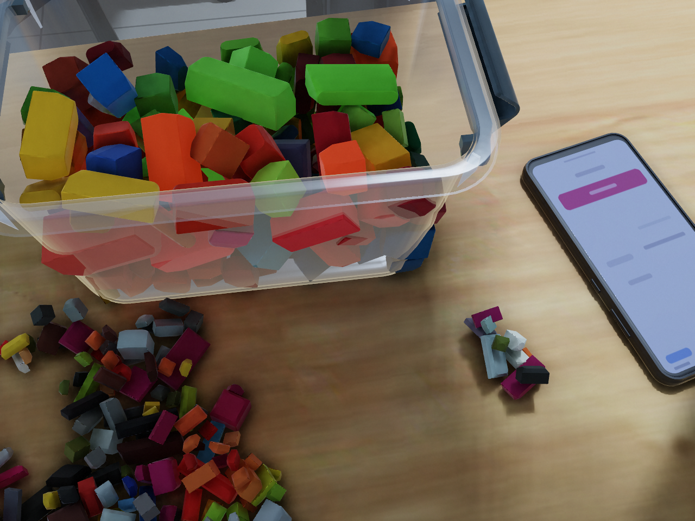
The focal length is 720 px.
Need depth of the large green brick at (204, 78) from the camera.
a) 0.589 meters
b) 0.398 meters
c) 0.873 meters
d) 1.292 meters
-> b
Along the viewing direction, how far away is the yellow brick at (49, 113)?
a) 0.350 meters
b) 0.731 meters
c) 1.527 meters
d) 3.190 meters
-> a
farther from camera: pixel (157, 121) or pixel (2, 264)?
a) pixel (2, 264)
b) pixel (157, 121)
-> a
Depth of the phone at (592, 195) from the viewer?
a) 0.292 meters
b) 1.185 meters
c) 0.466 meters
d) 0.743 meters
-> c
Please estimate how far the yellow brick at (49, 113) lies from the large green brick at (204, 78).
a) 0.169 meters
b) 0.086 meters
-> b
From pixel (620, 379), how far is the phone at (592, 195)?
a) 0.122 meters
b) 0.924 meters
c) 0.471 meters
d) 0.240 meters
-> a
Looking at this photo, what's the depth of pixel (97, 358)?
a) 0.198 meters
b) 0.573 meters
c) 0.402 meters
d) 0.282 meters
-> c
